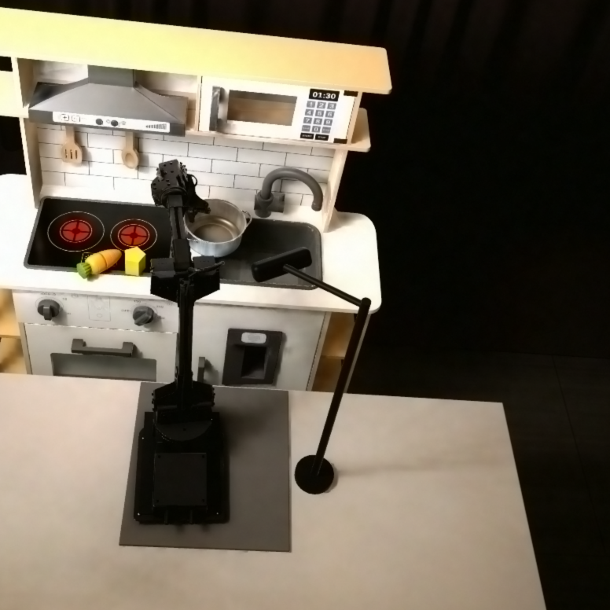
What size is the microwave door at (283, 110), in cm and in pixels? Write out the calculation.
Physical span ≈ 26.6 cm
Opposite edges: (200, 103), (350, 117)
Span in pixels = √((350 − 200)² + (117 − 103)²) = 151 px
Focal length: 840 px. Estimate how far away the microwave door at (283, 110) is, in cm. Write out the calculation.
Depth = focal length × physical span ÷ span in pixels = 840 × 26.6 ÷ 151 = 148.0 cm
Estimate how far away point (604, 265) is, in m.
2.597
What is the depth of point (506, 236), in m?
2.628
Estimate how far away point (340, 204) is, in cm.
262.5
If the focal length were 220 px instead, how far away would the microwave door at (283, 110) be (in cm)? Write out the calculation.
Depth = focal length × physical span ÷ span in pixels = 220 × 26.6 ÷ 151 = 38.8 cm
